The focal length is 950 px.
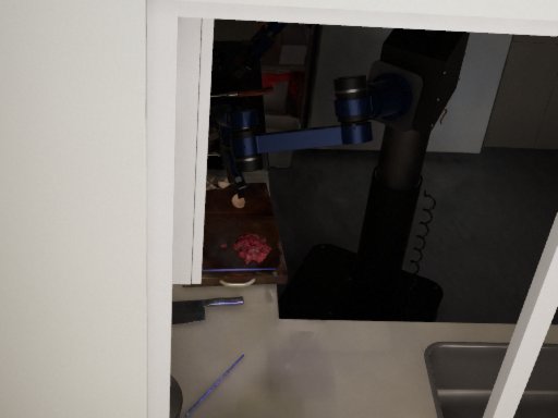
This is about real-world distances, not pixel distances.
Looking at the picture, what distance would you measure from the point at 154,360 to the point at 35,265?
1.016ft

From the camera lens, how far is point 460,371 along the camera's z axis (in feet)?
9.206

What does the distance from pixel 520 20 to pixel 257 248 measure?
173.3 centimetres

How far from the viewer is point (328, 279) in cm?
347.8

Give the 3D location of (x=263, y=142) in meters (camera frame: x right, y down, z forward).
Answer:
(-0.040, -0.171, 2.427)

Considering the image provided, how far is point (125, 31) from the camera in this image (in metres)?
1.190

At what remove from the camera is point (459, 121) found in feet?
15.265

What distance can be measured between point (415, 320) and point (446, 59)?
113.2 cm

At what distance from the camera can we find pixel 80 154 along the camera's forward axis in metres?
1.310

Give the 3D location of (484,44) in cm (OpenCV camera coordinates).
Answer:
(94.7, -76.1, 437.6)

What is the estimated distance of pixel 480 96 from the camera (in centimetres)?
456.4

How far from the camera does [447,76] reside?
2.652 m

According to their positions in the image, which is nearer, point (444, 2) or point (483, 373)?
point (444, 2)

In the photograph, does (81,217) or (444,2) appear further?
(81,217)

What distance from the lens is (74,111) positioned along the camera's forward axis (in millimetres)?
1264

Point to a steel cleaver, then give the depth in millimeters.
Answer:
(179, 312), 2726 millimeters

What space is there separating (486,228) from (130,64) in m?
3.383

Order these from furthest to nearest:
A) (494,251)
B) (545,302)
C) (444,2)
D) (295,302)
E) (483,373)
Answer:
(494,251), (295,302), (483,373), (545,302), (444,2)
